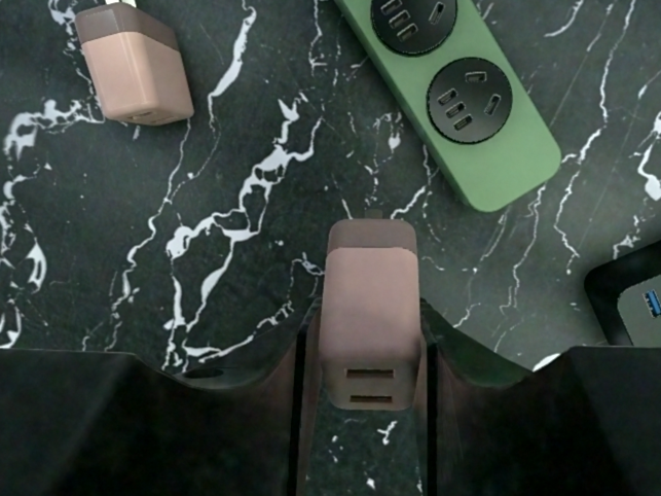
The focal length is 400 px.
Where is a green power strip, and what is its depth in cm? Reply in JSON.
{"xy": [515, 152], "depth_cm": 17.4}
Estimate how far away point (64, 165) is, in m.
0.22
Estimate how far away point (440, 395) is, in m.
0.09
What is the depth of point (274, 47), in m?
0.20
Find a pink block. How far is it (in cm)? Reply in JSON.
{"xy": [126, 90], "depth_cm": 17.0}
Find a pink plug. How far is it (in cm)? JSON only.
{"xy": [358, 276], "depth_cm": 10.7}
